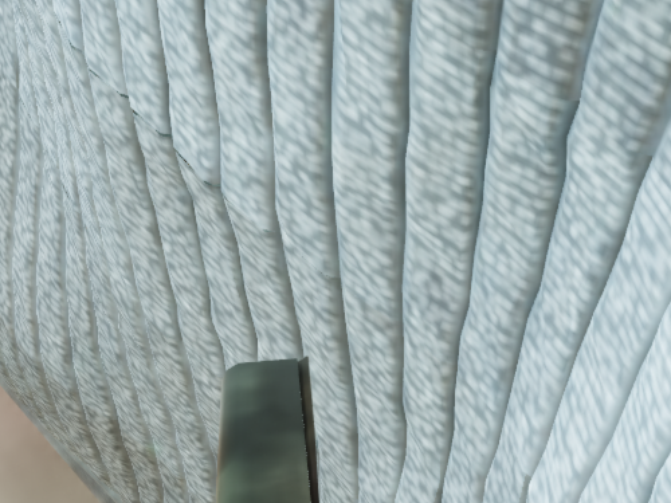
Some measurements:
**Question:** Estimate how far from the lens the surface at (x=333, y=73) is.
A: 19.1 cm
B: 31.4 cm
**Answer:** A

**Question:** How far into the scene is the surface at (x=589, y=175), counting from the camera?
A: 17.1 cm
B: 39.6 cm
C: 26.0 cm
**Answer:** A

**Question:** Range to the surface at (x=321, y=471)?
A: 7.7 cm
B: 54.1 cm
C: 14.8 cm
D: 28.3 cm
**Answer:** D

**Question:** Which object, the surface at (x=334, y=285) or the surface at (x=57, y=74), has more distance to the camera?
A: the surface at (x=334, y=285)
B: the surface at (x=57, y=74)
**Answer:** B

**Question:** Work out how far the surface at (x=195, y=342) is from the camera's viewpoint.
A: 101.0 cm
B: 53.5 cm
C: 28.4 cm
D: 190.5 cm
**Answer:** C

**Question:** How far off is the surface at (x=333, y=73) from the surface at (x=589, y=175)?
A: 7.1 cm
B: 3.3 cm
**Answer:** B

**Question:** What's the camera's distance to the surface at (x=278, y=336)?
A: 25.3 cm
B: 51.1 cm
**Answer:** A

